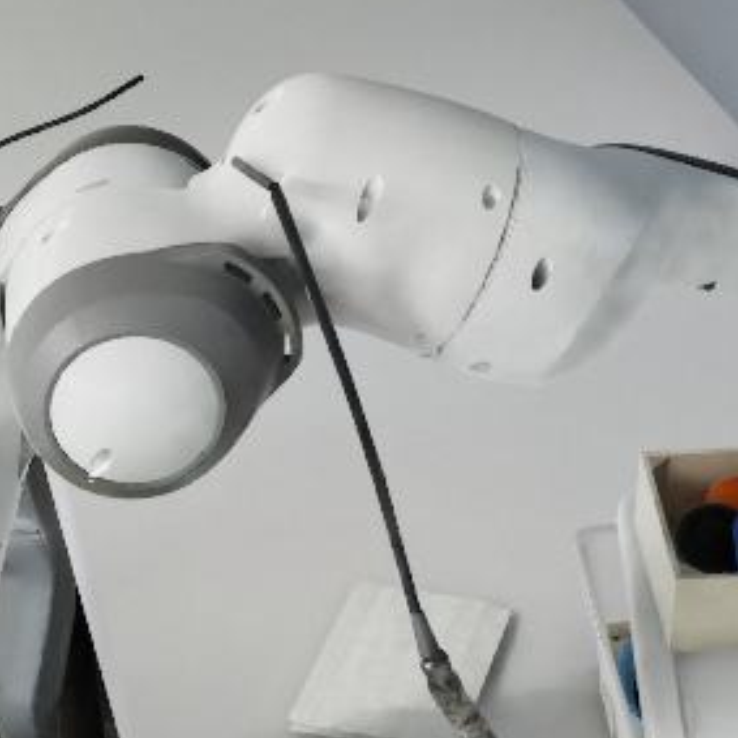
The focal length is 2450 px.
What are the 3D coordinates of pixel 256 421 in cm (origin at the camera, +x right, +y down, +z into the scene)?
(-9.3, 4.3, 202.7)

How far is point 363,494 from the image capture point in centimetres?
192.9

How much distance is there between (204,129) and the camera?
8.270 feet

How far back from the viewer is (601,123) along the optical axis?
251.4 cm

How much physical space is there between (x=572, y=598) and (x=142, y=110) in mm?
957

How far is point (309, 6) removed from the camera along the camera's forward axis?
2.801 meters

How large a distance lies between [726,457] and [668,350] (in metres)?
0.489

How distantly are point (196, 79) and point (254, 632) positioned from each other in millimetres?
995

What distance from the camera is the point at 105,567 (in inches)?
72.83

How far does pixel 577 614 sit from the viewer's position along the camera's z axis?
178.8 cm

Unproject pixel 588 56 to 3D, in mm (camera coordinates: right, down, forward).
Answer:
(238, -340, 2664)

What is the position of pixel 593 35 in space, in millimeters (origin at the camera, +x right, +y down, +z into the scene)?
(248, -369, 2714)

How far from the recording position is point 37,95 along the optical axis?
102.43 inches

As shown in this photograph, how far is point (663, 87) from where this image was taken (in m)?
2.590

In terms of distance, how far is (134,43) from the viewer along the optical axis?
2.719 metres

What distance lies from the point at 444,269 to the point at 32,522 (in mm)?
1438

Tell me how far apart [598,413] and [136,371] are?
108.4 centimetres
